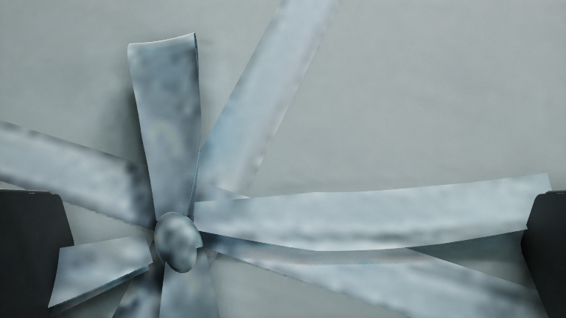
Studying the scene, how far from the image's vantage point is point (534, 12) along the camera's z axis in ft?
0.399

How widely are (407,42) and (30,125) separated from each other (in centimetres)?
7.0

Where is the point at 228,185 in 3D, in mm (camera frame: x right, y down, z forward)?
(-9, 5, 106)

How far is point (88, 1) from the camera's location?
0.403 ft

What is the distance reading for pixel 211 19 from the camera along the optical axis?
121mm

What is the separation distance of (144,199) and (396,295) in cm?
4.4

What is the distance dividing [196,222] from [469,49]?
6.0cm

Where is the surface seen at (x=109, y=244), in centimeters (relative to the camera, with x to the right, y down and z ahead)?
(-2.7, 1.3, 9.7)

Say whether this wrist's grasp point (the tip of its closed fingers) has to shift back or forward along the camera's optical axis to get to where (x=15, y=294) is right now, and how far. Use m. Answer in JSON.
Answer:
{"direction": "back", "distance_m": 0.019}

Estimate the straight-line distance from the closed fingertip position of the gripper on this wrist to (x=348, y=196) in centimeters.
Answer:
1.1

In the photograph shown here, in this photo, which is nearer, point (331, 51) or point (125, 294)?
point (125, 294)

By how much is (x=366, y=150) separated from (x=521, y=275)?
3.2 cm

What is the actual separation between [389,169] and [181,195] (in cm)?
3.5

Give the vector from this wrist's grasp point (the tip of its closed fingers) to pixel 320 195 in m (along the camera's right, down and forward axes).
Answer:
(0.004, -0.003, 0.006)

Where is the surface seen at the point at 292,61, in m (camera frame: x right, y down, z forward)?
(0.002, -0.018, 0.116)

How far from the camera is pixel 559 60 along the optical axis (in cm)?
11.7

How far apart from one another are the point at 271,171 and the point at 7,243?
0.045m

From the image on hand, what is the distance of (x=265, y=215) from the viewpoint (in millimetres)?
102

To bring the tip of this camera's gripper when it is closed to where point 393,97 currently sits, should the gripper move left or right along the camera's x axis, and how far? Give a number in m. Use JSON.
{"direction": "right", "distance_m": 0.017}

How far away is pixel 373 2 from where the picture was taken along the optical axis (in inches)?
4.83

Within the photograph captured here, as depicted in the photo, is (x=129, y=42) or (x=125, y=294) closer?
(x=125, y=294)

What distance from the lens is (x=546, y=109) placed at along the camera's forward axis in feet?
0.369

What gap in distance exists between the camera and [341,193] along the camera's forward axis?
0.105 meters

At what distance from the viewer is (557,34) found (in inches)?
4.70
